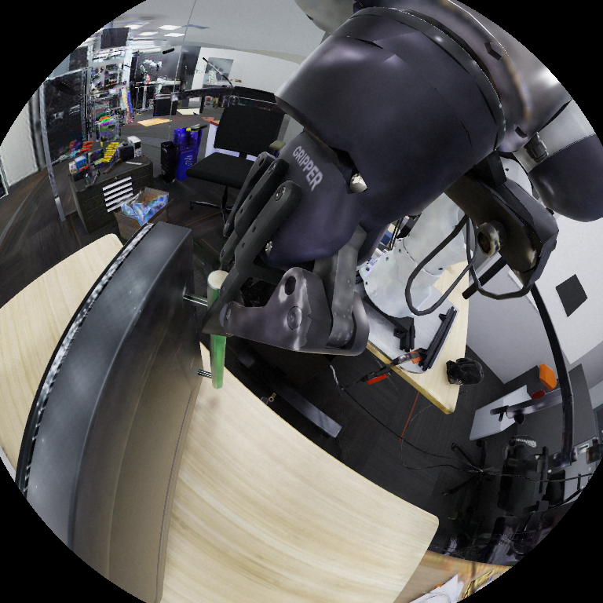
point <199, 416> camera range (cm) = 27.0
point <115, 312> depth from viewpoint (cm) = 7.5
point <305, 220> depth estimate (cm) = 7.2
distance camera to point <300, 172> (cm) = 8.2
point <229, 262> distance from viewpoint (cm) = 13.0
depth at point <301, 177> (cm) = 8.0
